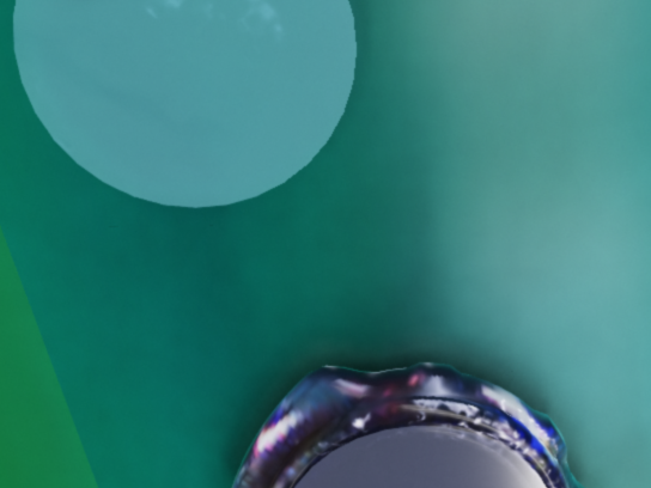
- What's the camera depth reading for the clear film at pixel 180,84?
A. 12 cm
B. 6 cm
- A
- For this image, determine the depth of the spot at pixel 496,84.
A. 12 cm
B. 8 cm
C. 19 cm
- A
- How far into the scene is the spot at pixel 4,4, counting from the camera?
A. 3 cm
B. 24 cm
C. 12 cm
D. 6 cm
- C
